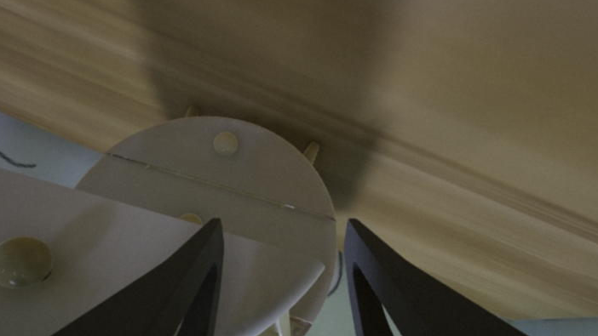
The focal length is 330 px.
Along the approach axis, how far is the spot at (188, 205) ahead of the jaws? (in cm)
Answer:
12.7
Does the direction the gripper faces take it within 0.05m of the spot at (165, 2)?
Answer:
Nope.
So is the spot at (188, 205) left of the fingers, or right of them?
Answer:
left
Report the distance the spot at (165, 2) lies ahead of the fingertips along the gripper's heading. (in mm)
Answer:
199
